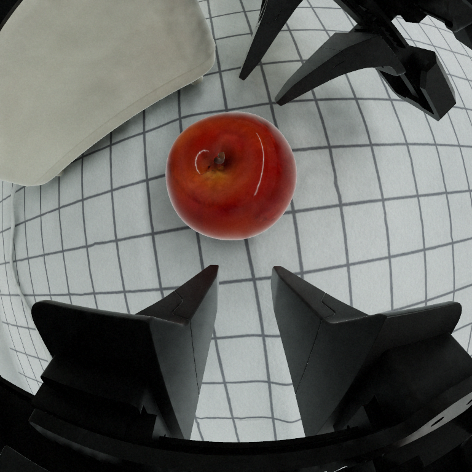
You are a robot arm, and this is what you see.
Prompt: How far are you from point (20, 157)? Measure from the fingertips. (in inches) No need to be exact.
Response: 8 inches

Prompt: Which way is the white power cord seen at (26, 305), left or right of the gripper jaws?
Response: left

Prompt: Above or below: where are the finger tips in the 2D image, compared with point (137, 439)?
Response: above

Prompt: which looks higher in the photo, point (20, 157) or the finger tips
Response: point (20, 157)

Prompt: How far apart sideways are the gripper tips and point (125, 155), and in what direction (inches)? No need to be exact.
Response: 4 inches left

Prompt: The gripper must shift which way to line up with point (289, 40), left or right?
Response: right

